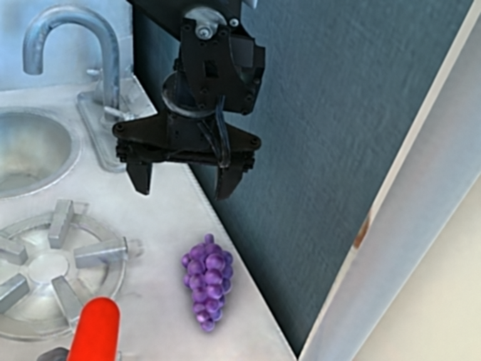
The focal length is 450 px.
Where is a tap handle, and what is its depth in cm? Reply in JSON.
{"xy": [130, 116], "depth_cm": 49.6}
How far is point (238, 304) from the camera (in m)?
0.41
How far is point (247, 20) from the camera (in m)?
0.40
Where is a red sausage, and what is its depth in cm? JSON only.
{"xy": [99, 323], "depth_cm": 24.6}
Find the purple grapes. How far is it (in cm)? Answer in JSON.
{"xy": [216, 268], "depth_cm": 39.2}
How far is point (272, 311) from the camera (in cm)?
47.4
